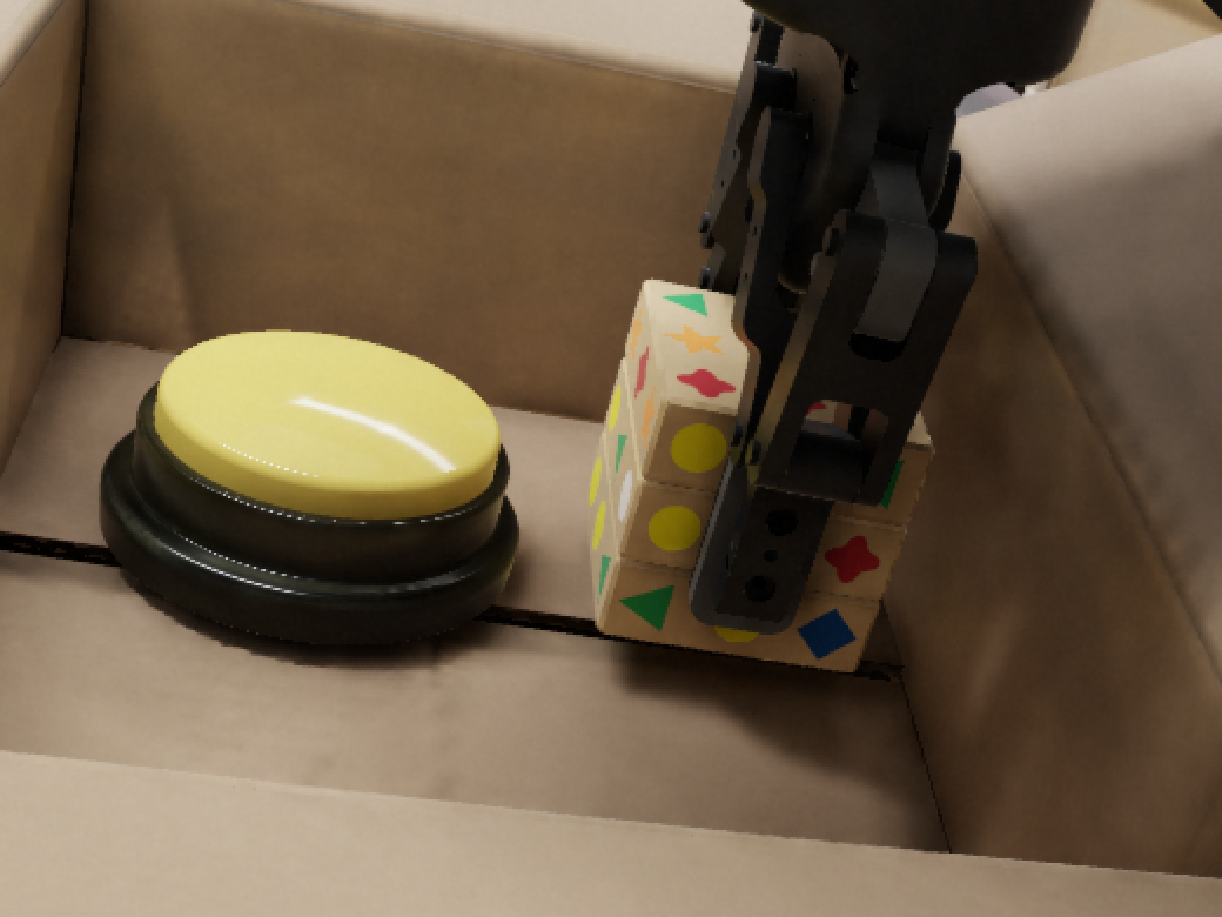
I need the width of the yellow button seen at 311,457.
Width-wise, the yellow button seen at 311,457 comes in at 83 millimeters.
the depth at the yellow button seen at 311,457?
The yellow button seen at 311,457 has a depth from the camera of 400 millimeters.
